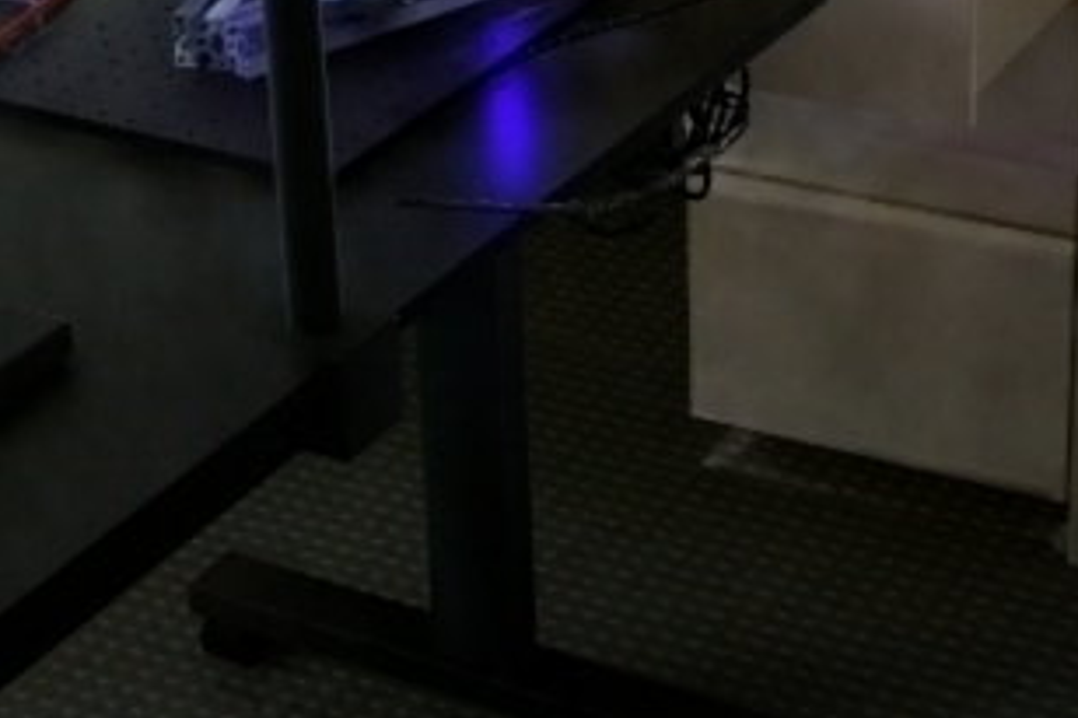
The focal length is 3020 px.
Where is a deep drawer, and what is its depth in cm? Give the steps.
Location: (950, 362)
Edges: (690, 294), (1074, 368)
Span in pixels = √((1074 - 690)² + (368 - 294)²) = 391 px
True span ≈ 39.3 cm
Depth = focal length × true span / span in pixels = 3020 × 39.3 / 391 = 303.5 cm
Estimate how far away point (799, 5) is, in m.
2.276
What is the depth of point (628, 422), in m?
3.149
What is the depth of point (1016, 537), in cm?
292.6
